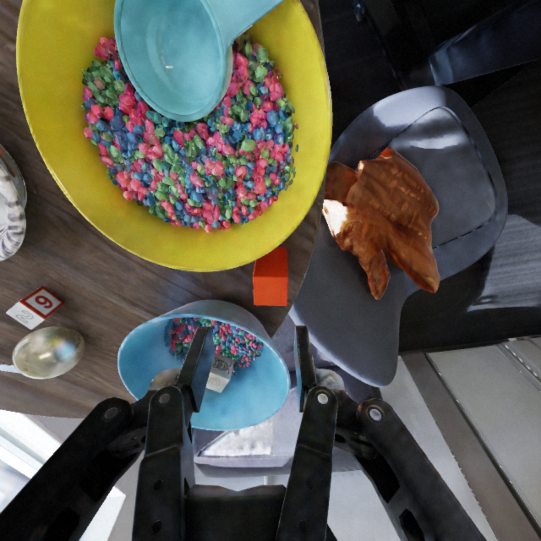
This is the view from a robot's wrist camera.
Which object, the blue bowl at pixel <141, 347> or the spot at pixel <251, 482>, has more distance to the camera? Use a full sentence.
Of the blue bowl at pixel <141, 347> and the spot at pixel <251, 482>, the camera is farther from the spot at pixel <251, 482>.

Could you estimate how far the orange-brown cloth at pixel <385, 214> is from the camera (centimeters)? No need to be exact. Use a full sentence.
Relative to the camera, the orange-brown cloth at pixel <385, 214> sits at a depth of 73 cm.

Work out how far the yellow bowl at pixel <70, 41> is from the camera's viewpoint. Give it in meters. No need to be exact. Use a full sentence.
Looking through the camera, the yellow bowl at pixel <70, 41> is about 0.14 m away.

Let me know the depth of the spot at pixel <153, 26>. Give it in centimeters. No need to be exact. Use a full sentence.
The spot at pixel <153, 26> is at a depth of 14 cm.

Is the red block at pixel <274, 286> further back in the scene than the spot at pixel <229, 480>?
No.

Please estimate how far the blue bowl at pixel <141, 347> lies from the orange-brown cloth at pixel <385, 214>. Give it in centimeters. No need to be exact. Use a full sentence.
The blue bowl at pixel <141, 347> and the orange-brown cloth at pixel <385, 214> are 71 cm apart.

